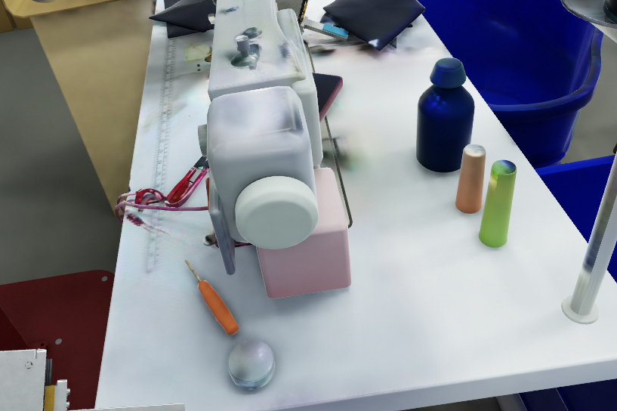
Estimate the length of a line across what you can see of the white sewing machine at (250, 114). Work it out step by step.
Physical size ~ 11.3 cm
Edge pixels: (207, 124), (317, 99)
Apparent size = sqrt((317 - 207)**2 + (124 - 99)**2) = 113 px
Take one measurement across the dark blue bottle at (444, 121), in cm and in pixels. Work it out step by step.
Physical size ~ 15.0 cm
Edge pixels: (440, 172), (450, 57)
Apparent size = sqrt((450 - 440)**2 + (172 - 57)**2) = 115 px
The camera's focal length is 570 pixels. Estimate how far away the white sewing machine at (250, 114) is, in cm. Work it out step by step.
Depth = focal length * physical size / apparent size = 570 * 11.3 / 113 = 57.0 cm
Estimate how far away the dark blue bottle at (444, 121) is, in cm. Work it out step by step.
Depth = focal length * physical size / apparent size = 570 * 15.0 / 115 = 74.3 cm
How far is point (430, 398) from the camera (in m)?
0.54
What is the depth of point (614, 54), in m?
2.14
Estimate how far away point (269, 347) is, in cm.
56.4
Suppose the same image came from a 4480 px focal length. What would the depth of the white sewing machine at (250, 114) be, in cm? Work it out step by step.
Depth = focal length * physical size / apparent size = 4480 * 11.3 / 113 = 448.0 cm
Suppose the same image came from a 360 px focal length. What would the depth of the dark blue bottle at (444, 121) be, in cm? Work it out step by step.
Depth = focal length * physical size / apparent size = 360 * 15.0 / 115 = 47.0 cm
